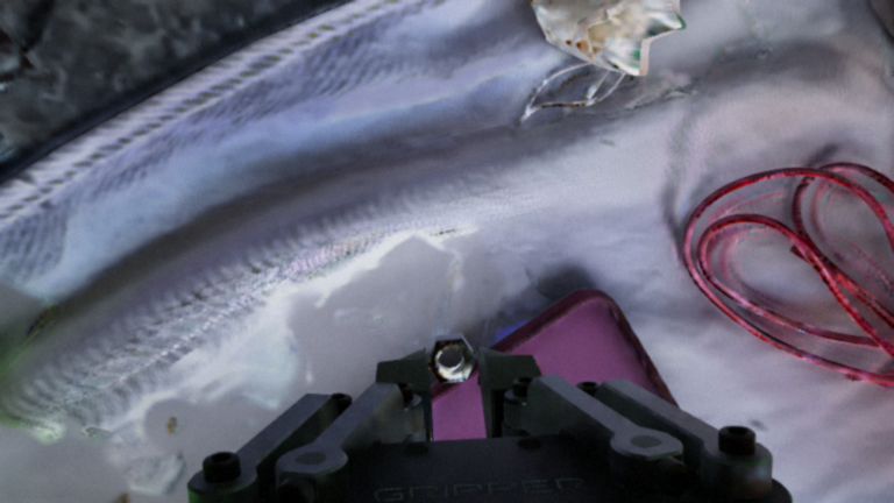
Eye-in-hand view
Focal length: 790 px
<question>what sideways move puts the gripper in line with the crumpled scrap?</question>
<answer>5.7 cm to the right</answer>
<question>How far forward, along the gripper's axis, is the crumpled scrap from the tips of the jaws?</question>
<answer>about 3.3 cm</answer>
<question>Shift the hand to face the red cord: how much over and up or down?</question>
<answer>14.0 cm to the right; 1.3 cm up</answer>
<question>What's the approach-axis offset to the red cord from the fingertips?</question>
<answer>about 4.9 cm</answer>
